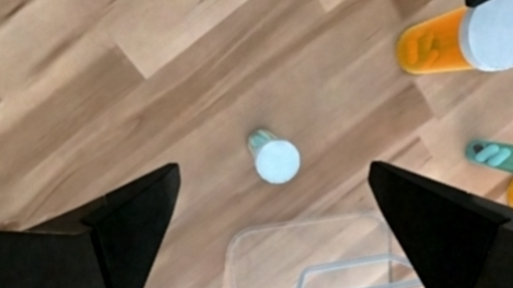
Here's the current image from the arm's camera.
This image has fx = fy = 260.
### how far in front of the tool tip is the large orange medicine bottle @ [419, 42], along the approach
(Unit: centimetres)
About 10.2 cm

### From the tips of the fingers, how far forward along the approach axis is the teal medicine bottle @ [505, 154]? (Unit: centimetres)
About 8.6 cm

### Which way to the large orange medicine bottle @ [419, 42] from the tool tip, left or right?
Right

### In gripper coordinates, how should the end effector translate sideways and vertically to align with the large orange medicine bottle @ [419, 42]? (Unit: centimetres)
11.2 cm right / 5.1 cm up

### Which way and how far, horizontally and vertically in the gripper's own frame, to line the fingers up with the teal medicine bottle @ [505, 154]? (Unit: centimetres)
18.8 cm right / 3.0 cm down

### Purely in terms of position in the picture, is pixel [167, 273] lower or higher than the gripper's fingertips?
Lower

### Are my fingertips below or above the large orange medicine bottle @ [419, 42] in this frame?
Below

